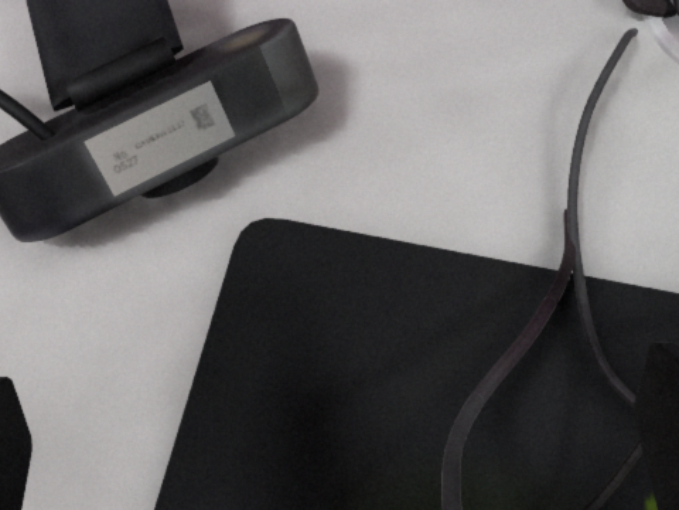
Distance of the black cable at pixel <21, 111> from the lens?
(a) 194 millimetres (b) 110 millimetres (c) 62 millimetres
(a)
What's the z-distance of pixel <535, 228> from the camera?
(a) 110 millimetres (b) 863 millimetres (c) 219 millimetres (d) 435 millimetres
(c)
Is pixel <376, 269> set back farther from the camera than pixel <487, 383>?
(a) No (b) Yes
(b)
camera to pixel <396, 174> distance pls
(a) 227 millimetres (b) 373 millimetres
(a)
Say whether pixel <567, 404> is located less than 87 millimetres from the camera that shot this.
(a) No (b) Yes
(a)
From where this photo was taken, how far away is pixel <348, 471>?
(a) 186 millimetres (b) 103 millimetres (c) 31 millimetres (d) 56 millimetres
(a)
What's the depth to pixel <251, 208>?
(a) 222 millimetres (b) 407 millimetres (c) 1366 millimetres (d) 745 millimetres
(a)
